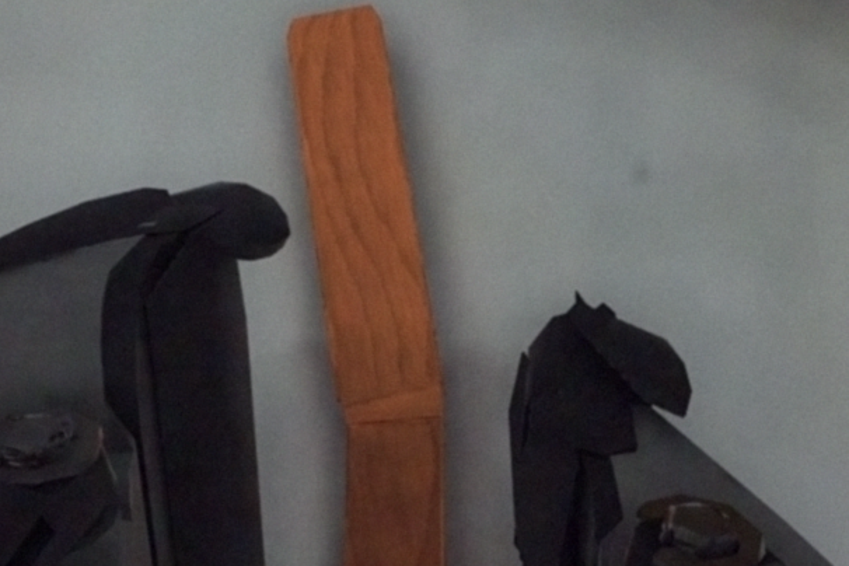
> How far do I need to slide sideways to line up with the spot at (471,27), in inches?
Right 0.5 in
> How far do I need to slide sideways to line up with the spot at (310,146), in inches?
Left 0.5 in
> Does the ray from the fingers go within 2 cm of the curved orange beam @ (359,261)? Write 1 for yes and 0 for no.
1
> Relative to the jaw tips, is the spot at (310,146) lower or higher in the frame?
Higher
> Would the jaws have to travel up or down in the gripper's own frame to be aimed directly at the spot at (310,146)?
Up
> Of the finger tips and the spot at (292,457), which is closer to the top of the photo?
The finger tips
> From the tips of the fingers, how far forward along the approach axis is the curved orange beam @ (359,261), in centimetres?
Roughly 2.1 cm
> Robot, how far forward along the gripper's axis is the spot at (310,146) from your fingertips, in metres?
Roughly 0.034 m
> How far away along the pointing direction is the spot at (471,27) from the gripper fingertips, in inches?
Roughly 2.3 in
